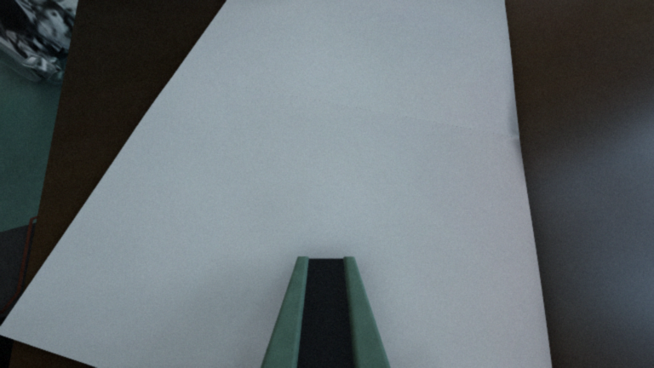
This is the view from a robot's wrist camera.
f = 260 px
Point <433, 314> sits 10.5 centimetres from the camera.
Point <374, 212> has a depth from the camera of 12.5 centimetres.
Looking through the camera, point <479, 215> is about 12.5 centimetres away.
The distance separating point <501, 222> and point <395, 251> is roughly 5.4 centimetres.
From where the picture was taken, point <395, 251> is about 11.7 centimetres away.
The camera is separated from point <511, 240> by 11.9 centimetres.
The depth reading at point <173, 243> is 12.0 centimetres.
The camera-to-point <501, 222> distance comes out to 12.3 centimetres.
